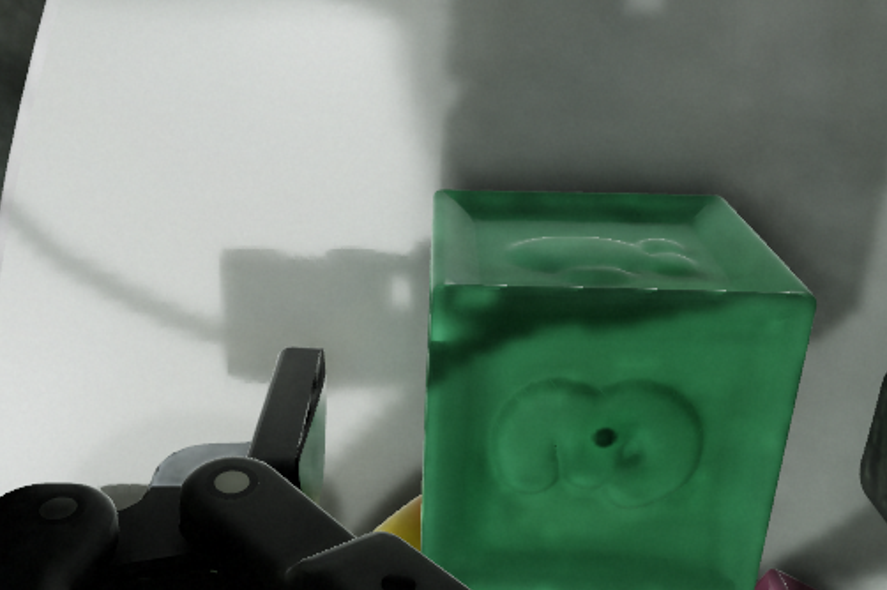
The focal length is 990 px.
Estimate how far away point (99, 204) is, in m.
0.194
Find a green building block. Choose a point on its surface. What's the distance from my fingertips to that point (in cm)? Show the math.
Where the fingertips would meet: pixel (581, 371), depth ≈ 17.0 cm
Green building block: pixel (555, 396), depth ≈ 15.0 cm
Forward = object depth − fingertip depth = 15.0 − 17.0 = -2.0 cm
Right of the fingertips ≈ -0.8 cm
Down from the fingertips ≈ 0.3 cm
Straight-line distance = √(forward² + right² + down²) = √((-2.0)² + (-0.8)² + 0.3²) = 2.2 cm
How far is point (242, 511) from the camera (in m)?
0.108
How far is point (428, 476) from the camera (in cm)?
15.4
